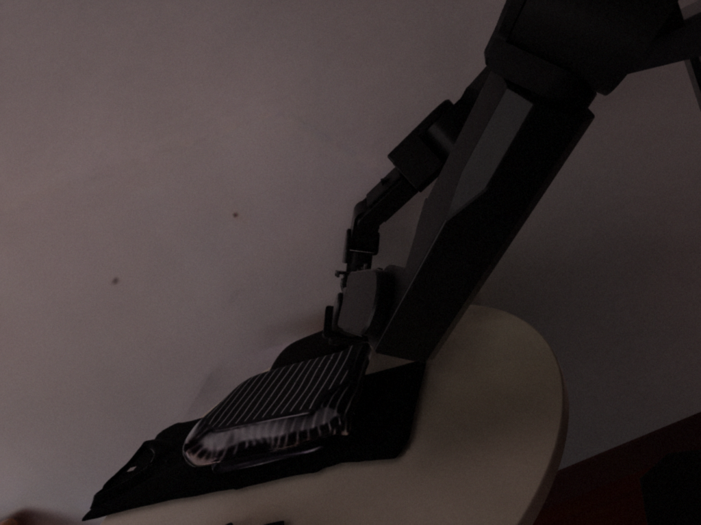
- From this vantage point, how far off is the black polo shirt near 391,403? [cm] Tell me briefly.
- 78.6 cm, roughly.
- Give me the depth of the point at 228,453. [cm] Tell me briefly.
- About 79.7 cm.
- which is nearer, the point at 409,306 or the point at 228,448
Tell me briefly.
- I'd say the point at 409,306.
